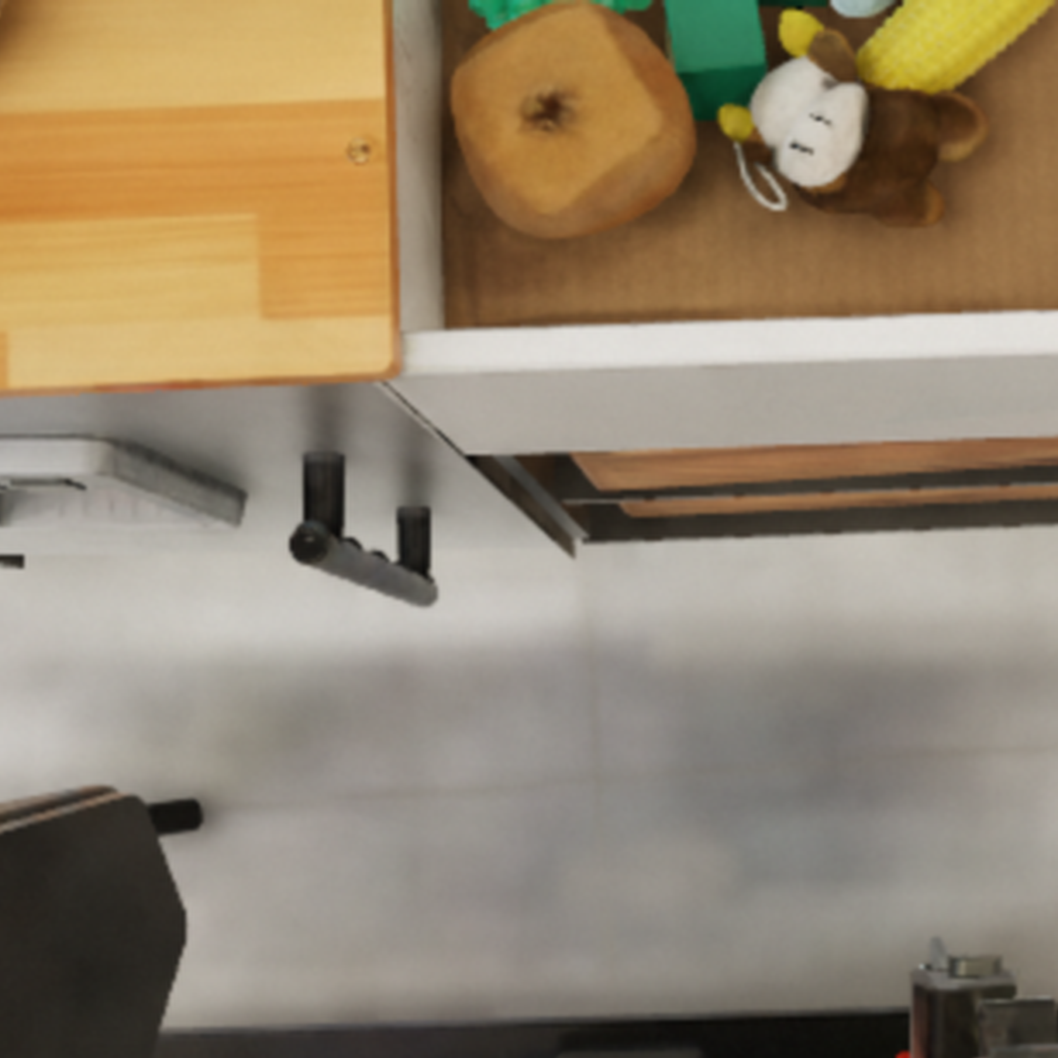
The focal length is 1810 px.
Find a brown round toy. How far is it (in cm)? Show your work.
Location: (597, 118)
Edges: (519, 17), (622, 223)
Span in pixels = sqrt((622 - 519)**2 + (223 - 17)**2) = 230 px
Real span ~ 6.8 cm
Distance from the camera = focal length * real span / span in pixels = 1810 * 6.8 / 230 = 53.5 cm
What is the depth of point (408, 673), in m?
1.067
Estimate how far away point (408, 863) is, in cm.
106.1
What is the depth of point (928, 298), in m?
0.587
